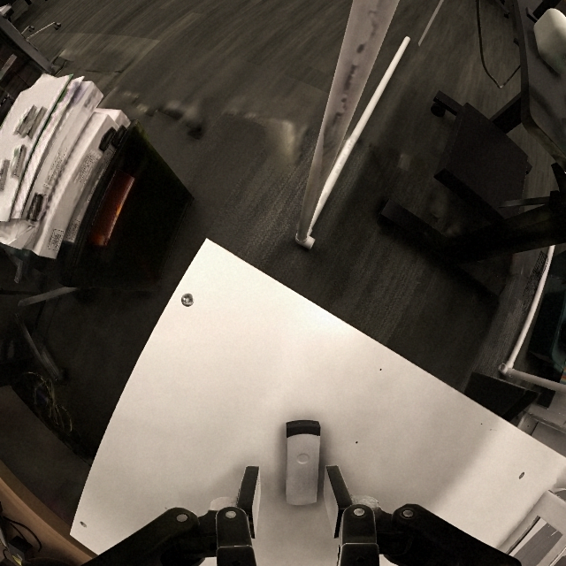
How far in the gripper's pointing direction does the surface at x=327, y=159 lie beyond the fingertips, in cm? 22.2 centimeters
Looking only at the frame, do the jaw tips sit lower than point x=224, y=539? no
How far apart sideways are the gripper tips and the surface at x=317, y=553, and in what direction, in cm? 2.0 centimeters to the right
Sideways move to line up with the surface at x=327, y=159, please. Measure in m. 0.059 meters to the right
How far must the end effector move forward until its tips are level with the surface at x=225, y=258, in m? 0.007 meters
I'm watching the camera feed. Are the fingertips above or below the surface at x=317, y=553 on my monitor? above
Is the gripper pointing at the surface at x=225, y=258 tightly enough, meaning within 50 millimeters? no
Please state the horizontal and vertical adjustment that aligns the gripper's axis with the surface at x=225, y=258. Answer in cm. 3.4 centimeters to the left / 11.8 centimeters up
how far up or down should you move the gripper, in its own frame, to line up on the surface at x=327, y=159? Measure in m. 0.296 meters up
